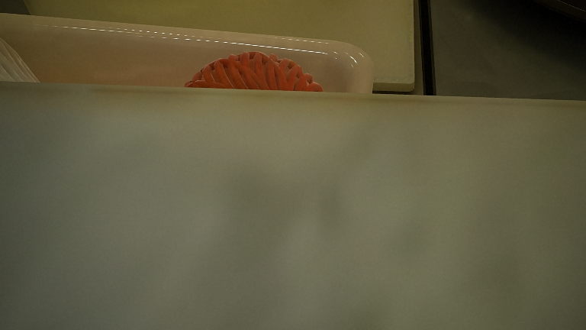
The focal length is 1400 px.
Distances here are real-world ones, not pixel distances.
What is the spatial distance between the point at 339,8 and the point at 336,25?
1.9 cm

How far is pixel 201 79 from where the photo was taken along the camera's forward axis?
754 mm

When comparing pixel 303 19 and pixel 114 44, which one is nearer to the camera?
pixel 114 44

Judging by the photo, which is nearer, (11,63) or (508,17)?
(11,63)

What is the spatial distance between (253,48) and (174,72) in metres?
0.051

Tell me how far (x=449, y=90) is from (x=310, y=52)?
0.162 metres

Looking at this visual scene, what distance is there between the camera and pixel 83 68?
32.74 inches

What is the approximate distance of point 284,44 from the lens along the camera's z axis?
0.808 m

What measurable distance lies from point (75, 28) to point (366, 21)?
0.237 meters

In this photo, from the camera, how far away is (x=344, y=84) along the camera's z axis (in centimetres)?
80.3

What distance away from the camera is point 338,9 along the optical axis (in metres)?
0.982

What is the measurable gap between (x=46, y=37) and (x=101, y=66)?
36 millimetres

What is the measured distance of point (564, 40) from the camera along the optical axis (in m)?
0.972

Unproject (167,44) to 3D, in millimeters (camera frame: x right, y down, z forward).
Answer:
(-73, -70, 813)

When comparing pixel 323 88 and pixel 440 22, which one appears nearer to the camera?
pixel 323 88

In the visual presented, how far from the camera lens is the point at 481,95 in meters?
0.934

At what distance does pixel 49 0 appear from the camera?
988 mm

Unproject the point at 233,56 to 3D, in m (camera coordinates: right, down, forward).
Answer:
(-0.032, -0.058, 0.752)

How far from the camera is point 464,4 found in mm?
999

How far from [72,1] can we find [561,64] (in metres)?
0.343

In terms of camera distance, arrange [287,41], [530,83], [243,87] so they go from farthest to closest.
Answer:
[530,83] → [287,41] → [243,87]

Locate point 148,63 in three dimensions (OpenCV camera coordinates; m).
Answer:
(-0.085, -0.059, 0.824)

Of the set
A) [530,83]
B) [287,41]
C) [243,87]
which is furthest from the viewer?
[530,83]
